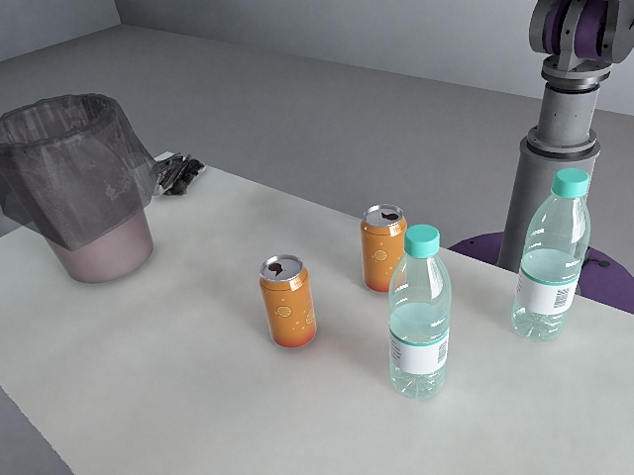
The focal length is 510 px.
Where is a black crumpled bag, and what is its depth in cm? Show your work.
Pixel: (170, 185)
Opposite edges: (177, 195), (181, 155)
Apparent size = sqrt((181 - 177)**2 + (195 - 155)**2) = 40 px
True size ~ 8.8 cm
Depth = focal length * true size / apparent size = 510 * 8.8 / 40 = 112.2 cm
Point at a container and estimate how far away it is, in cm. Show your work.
Pixel: (72, 198)
Opposite edges: (1, 206), (131, 127)
Apparent size = sqrt((131 - 1)**2 + (206 - 127)**2) = 152 px
True size ~ 22.0 cm
Depth = focal length * true size / apparent size = 510 * 22.0 / 152 = 73.8 cm
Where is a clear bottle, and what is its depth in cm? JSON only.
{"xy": [554, 231], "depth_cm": 54.8}
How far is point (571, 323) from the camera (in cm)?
67.0
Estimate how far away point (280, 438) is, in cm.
59.2
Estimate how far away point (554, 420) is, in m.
0.567
